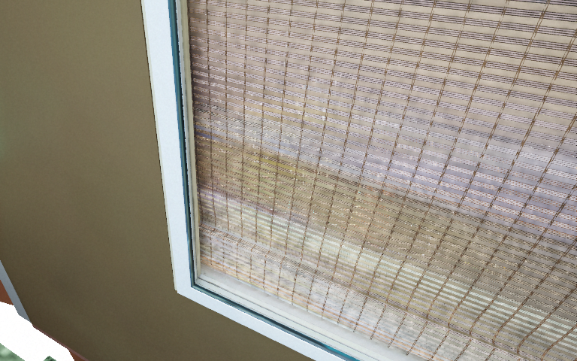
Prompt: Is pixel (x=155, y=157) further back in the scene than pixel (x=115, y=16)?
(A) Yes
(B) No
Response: A

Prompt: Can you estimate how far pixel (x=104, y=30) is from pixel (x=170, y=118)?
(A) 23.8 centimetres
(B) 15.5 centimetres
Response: A

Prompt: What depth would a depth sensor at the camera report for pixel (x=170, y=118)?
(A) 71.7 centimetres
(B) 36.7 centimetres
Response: A

